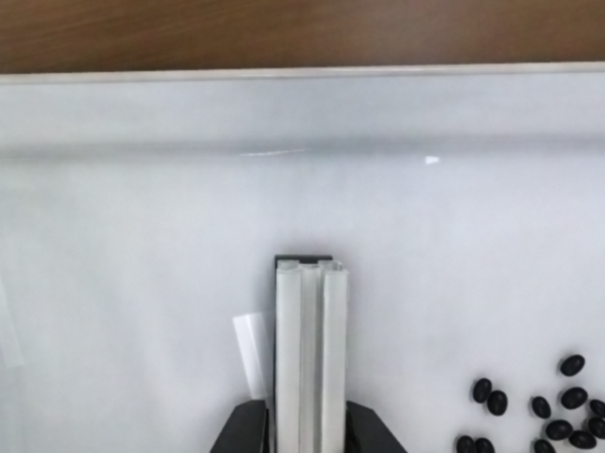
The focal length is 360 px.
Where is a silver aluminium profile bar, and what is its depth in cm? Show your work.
Pixel: (302, 442)
Edges: (273, 388), (346, 389)
Size in the image = √((346 - 273)² + (389 - 388)²) = 73 px
True size ≈ 2.0 cm
Distance from the camera = focal length · true size / size in the image = 360 · 2.0 / 73 = 9.9 cm
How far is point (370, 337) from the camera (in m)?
0.124
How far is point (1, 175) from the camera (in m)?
0.118
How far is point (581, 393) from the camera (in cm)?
12.2
